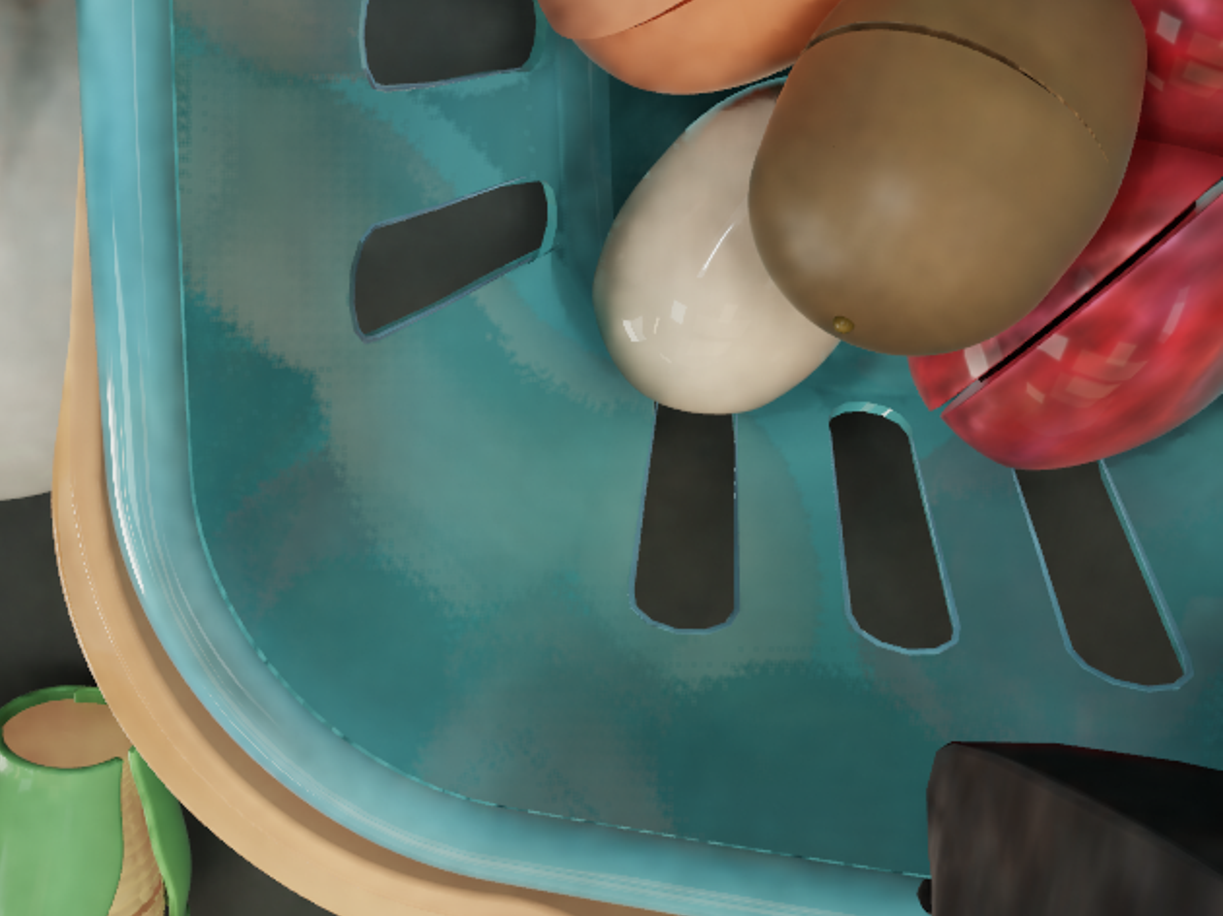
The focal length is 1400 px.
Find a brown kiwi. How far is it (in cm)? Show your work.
Pixel: (961, 173)
Edge pixels: (795, 62), (1106, 217)
Size in pixels = sqrt((1106 - 795)^2 + (217 - 62)^2) = 347 px
Real size: about 4.4 cm
Depth = focal length * real size / size in pixels = 1400 * 4.4 / 347 = 17.8 cm
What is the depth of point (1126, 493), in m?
0.22
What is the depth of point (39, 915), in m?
0.27
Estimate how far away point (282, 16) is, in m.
0.15
